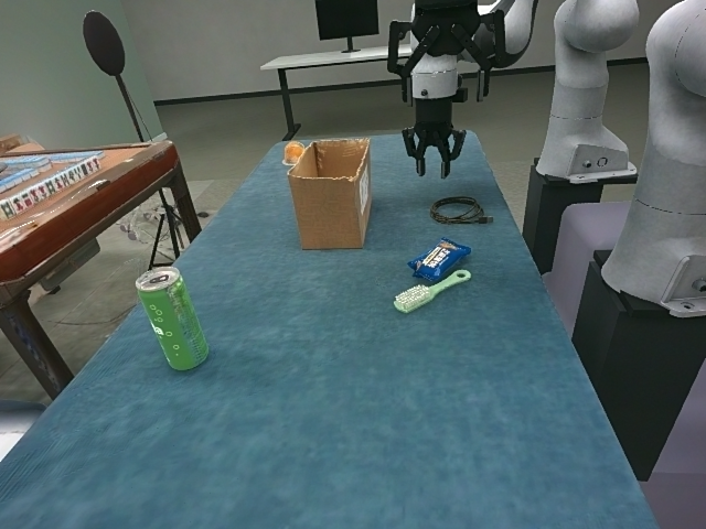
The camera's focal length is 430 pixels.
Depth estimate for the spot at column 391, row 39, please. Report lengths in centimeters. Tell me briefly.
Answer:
The depth of the spot at column 391, row 39 is 53.8 cm.
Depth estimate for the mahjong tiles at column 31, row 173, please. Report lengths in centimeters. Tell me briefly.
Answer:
The depth of the mahjong tiles at column 31, row 173 is 154.1 cm.
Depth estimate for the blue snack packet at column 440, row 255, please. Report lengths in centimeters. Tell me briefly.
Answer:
The depth of the blue snack packet at column 440, row 255 is 74.8 cm.
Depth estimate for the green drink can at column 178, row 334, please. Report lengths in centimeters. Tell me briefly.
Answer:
The depth of the green drink can at column 178, row 334 is 57.3 cm.
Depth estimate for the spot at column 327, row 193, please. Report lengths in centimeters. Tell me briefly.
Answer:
The depth of the spot at column 327, row 193 is 80.0 cm.
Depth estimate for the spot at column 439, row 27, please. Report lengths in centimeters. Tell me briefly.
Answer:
The depth of the spot at column 439, row 27 is 52.3 cm.
